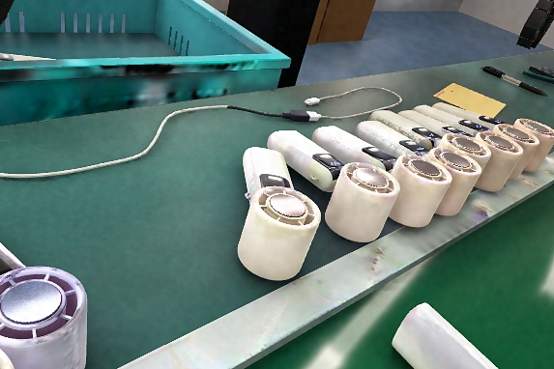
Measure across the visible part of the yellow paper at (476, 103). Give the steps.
Actual span ≈ 10.1 cm
Opposite edges: (442, 89), (498, 112)
Span in the image = √((498 - 442)² + (112 - 89)²) = 61 px
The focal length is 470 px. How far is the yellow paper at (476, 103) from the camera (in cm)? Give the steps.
Depth = focal length · actual span / span in the image = 470 · 10.1 / 61 = 77.8 cm
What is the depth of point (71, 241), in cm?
36.4
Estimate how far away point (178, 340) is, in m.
0.312
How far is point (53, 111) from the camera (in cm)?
54.5
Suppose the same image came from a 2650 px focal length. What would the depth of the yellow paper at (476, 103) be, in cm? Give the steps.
Depth = focal length · actual span / span in the image = 2650 · 10.1 / 61 = 438.8 cm
